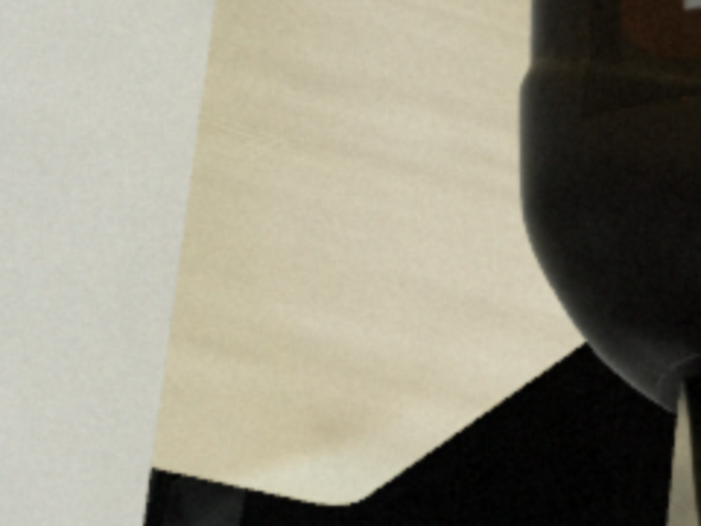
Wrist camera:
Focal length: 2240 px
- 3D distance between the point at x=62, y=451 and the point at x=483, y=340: 24.8 cm
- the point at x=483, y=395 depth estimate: 54.5 cm
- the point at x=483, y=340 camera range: 51.4 cm
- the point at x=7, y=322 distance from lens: 27.7 cm
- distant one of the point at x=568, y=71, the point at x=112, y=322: the point at x=112, y=322
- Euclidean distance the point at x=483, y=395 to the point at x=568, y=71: 37.6 cm
